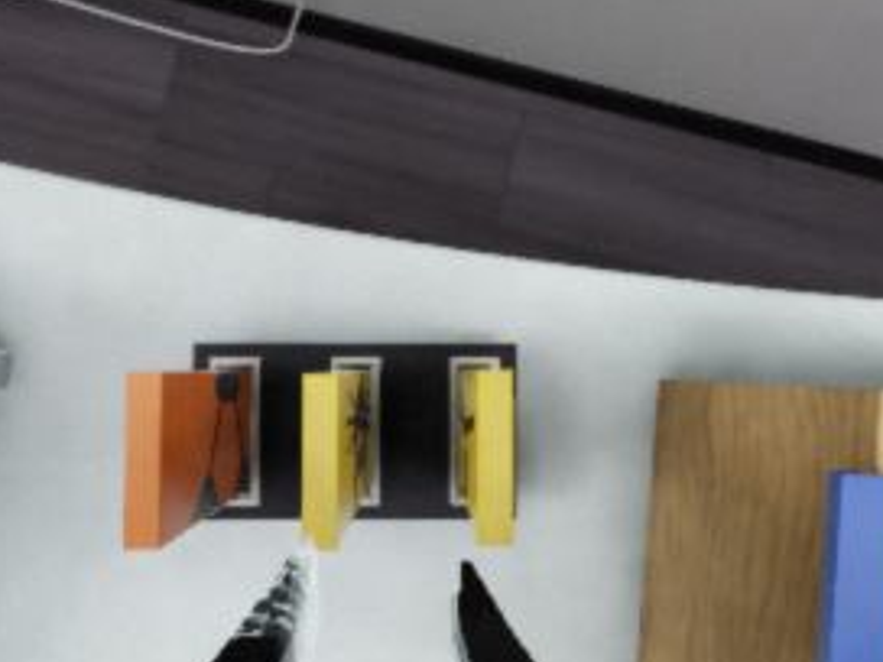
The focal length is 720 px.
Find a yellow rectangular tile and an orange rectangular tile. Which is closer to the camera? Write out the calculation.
Yellow rectangular tile: pixel (478, 397), depth ≈ 13.9 cm
Orange rectangular tile: pixel (199, 446), depth ≈ 16.0 cm
Comparison: 13.9 < 16.0
Closer to the camera: yellow rectangular tile
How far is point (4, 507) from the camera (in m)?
0.232
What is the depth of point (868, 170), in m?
0.898
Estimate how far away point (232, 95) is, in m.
0.905
